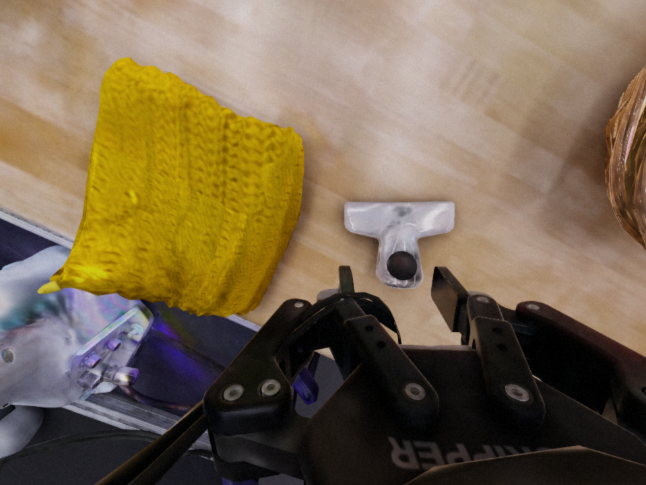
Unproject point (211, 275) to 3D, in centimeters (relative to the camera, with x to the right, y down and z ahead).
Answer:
(-8.4, 2.5, 20.2)

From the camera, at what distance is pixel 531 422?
0.060m

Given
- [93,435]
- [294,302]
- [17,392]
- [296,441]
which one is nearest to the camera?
[296,441]

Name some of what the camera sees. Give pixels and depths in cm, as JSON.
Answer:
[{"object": "brown wicker basket", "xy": [626, 128], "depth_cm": 13.0}, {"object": "yellow knitted cloth", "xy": [195, 239], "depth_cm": 19.3}, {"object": "clip", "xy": [438, 217], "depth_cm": 20.6}]

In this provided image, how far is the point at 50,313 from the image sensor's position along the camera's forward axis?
0.885ft

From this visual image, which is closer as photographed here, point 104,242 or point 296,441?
point 296,441

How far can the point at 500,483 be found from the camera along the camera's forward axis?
3.3 cm

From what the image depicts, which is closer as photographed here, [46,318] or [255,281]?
[255,281]

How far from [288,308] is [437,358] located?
0.196 ft

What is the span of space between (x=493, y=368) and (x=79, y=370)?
0.417 metres

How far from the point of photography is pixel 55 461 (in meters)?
0.500

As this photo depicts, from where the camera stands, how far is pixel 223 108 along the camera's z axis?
17.0cm

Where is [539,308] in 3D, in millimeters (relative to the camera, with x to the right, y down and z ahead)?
(91, 28, 108)

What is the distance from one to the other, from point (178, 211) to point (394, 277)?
0.163m

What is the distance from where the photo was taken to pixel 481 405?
69 mm

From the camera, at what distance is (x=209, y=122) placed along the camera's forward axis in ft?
0.541

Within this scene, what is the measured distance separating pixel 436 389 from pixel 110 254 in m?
0.215

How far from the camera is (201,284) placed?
0.673ft
